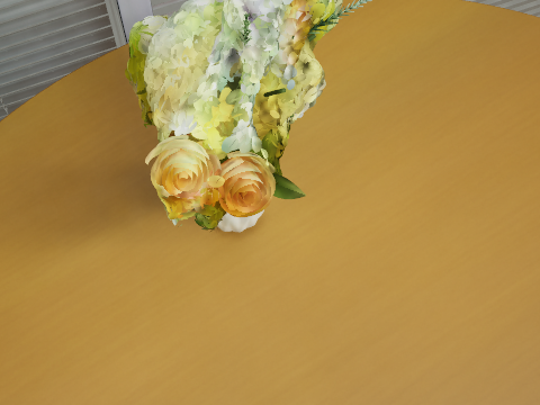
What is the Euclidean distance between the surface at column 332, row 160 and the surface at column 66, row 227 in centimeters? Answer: 25.2 centimeters
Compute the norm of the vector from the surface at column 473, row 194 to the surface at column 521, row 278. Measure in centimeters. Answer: 8.9 centimeters
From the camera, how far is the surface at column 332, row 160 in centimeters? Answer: 105.0 centimeters
